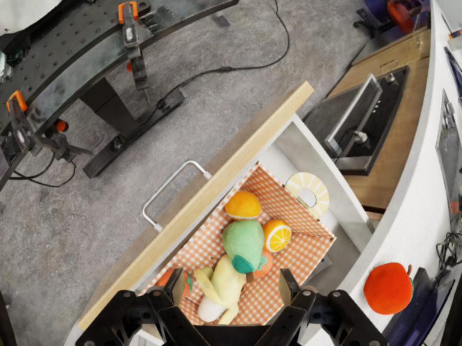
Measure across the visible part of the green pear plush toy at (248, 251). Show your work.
Physical size ~ 5.4 cm
Edge pixels: (225, 251), (262, 251)
Size in the image = 262 - 225 = 37 px
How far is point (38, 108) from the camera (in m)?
0.189
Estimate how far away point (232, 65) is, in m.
1.098
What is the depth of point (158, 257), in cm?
19.7
